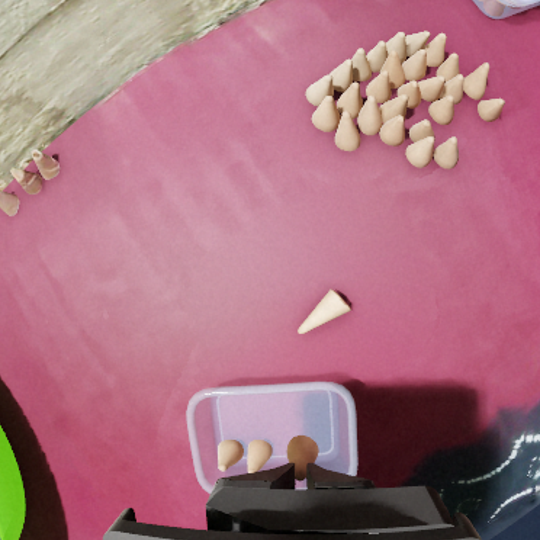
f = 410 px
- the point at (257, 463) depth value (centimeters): 24.9
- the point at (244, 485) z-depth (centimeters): 11.3
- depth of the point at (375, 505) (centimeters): 10.0
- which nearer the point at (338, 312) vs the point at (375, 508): point at (375, 508)
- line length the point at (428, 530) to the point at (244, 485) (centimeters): 5.6
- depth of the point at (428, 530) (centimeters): 8.4
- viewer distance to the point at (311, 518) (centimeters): 9.8
